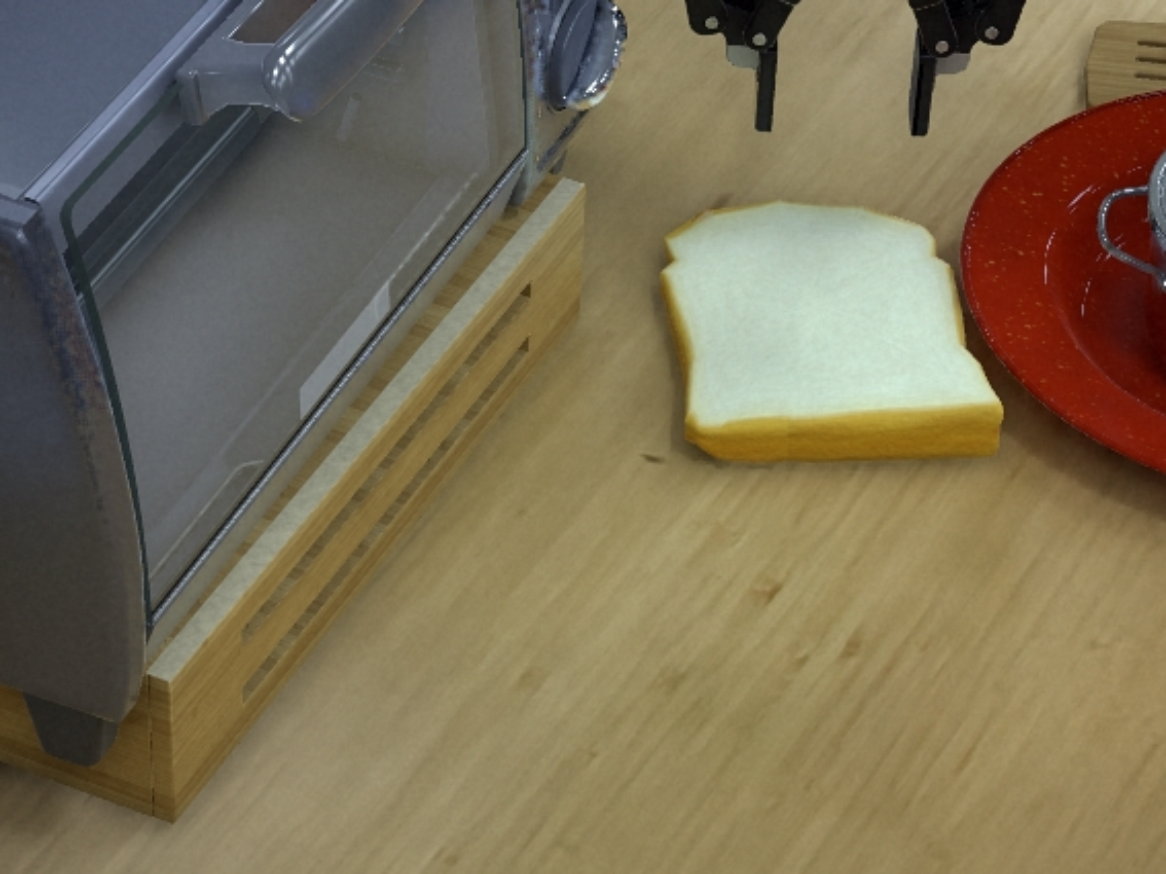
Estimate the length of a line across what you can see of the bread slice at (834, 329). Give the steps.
Real size ≈ 10.7 cm
Edge pixels: (672, 334), (964, 326)
Size in pixels = √((964 - 672)² + (334 - 326)²) = 292 px
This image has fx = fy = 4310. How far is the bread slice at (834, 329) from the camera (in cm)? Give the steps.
Distance = focal length · real size / size in pixels = 4310 · 10.7 / 292 = 157.9 cm
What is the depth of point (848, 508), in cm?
152.7
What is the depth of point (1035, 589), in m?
1.498
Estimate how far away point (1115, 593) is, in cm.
149.8
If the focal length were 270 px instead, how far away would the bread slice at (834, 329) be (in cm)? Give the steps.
Distance = focal length · real size / size in pixels = 270 · 10.7 / 292 = 9.9 cm
